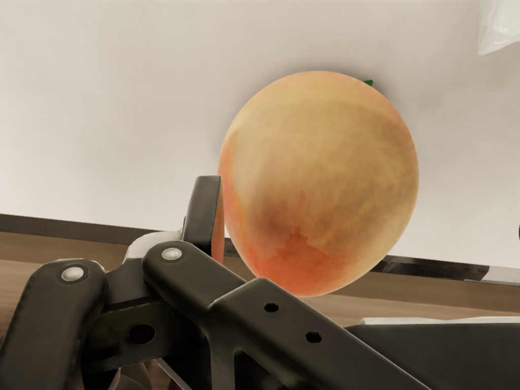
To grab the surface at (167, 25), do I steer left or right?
left
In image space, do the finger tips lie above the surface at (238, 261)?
yes
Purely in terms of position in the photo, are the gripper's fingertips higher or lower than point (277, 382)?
higher
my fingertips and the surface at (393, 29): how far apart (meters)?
about 0.061 meters
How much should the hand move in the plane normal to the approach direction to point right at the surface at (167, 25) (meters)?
left 0.064 meters; up 0.038 meters
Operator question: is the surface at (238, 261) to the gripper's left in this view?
yes
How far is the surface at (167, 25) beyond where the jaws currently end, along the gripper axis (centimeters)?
about 4.9 centimeters
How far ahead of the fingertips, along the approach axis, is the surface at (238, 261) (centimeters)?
about 25.3 centimeters
